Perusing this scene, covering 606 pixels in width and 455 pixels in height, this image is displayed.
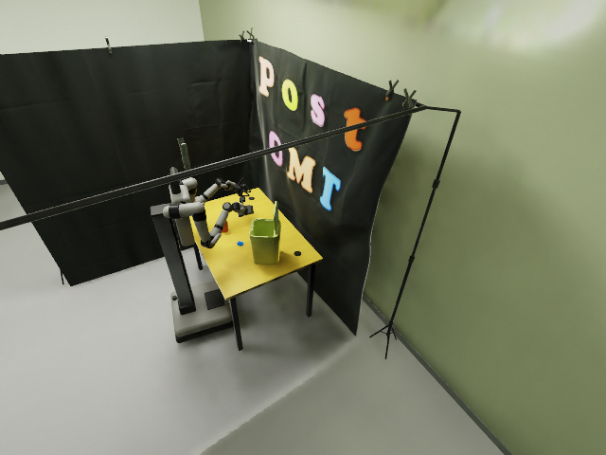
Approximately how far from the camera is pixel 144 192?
3.06 meters

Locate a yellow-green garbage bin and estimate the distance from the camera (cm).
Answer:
(267, 239), 232.5 cm

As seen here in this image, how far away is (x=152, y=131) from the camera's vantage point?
279.8 cm

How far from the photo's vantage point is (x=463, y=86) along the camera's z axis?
170.5 centimetres

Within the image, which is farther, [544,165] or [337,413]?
[337,413]

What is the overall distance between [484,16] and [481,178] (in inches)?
29.90

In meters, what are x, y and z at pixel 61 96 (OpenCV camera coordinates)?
(-1.723, -0.934, 2.360)

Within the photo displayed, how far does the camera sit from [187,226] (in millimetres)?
2287

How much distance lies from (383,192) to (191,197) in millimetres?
1436

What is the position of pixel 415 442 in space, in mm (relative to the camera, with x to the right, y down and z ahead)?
(768, 1468, 2269)

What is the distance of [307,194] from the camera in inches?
107.61

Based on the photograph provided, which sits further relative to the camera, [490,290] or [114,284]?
[114,284]

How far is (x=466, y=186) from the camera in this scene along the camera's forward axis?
1867 millimetres

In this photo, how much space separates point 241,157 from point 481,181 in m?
1.33

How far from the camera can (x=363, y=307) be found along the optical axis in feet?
10.32

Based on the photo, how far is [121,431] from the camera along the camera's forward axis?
226.6cm

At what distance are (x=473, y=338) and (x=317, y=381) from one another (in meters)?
1.18

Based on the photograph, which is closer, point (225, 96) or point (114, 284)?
point (225, 96)
